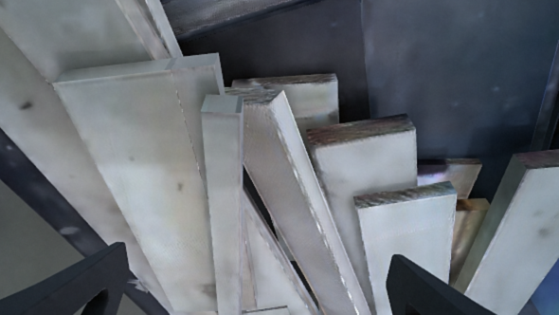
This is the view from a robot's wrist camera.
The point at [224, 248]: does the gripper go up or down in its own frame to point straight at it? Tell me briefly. The gripper should go down.
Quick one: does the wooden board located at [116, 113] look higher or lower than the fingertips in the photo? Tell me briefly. In the photo, the wooden board located at [116, 113] appears higher than the fingertips.
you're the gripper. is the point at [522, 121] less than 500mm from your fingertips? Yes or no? yes
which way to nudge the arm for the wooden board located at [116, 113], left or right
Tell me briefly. Should be left.
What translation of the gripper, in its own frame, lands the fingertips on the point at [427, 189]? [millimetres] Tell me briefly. Move the gripper 110mm to the right, 30mm down and 103mm forward.
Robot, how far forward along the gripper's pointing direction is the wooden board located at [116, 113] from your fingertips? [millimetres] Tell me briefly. That'd be 73mm.
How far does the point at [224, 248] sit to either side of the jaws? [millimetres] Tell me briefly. 24mm to the left, more or less.
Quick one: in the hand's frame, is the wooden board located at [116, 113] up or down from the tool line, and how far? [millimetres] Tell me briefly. Go 29mm up.
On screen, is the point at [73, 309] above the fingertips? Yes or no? No.
